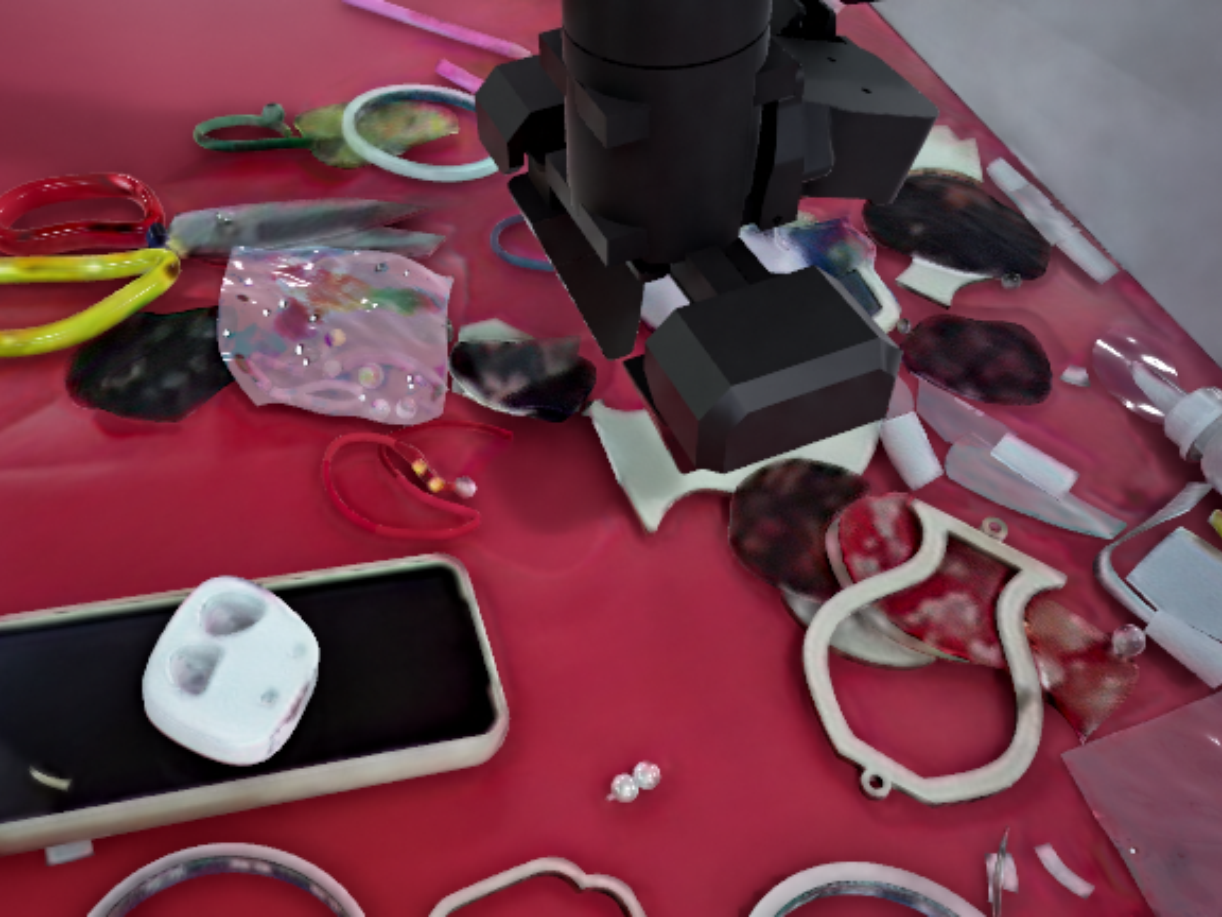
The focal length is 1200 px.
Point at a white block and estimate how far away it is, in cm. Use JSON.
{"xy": [198, 671], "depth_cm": 36.4}
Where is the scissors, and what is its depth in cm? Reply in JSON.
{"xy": [295, 232], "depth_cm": 55.4}
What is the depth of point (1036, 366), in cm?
53.9
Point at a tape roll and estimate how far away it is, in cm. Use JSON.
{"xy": [351, 113], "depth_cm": 63.4}
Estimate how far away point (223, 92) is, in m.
0.66
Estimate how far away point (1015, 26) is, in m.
0.66
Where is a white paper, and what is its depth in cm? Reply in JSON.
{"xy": [1180, 580], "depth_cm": 45.0}
